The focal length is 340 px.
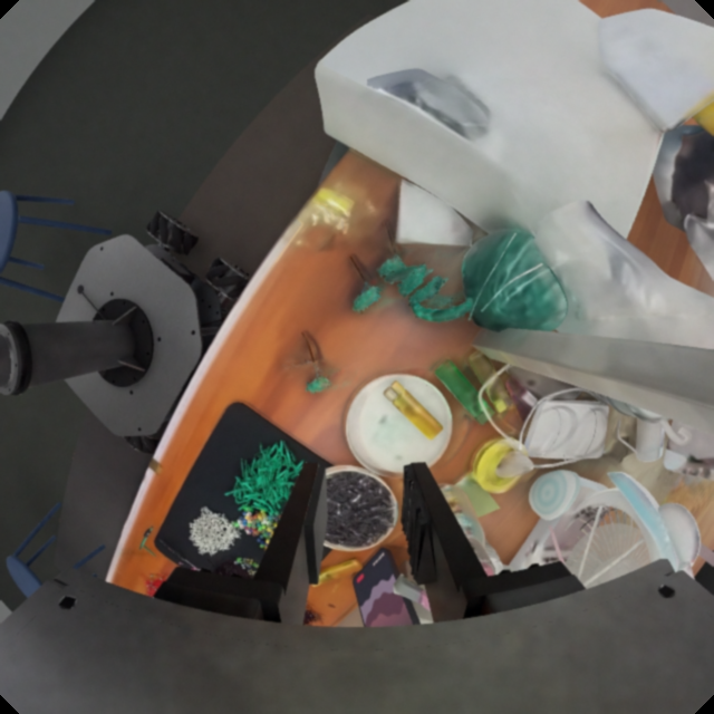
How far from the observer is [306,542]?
0.310 feet

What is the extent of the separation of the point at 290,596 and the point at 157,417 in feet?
3.04

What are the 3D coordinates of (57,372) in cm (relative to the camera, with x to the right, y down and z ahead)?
(-61.7, 3.1, 50.5)

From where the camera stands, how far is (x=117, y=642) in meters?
0.03

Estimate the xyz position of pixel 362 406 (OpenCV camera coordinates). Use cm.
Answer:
(0.5, 5.4, 36.4)

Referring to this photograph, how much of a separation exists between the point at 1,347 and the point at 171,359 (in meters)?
0.46

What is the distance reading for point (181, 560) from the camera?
394mm

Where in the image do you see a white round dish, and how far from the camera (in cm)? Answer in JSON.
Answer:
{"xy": [367, 426], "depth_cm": 36.7}

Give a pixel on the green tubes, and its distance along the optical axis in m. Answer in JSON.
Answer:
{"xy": [287, 462], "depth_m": 0.368}

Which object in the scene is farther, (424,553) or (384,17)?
(384,17)

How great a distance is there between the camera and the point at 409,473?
5.11 inches

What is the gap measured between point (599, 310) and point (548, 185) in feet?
0.39

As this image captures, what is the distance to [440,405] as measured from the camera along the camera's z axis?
363 millimetres

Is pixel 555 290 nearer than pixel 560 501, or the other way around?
pixel 555 290

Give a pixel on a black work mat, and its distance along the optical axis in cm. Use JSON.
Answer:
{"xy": [247, 428], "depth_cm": 37.0}

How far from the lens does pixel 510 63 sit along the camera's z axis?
20.9 cm

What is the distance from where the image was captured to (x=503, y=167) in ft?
0.73

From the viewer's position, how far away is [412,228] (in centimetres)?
34.5

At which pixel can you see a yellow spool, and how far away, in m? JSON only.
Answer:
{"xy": [507, 470], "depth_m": 0.354}

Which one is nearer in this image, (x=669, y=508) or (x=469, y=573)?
(x=469, y=573)

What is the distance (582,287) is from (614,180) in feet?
0.37
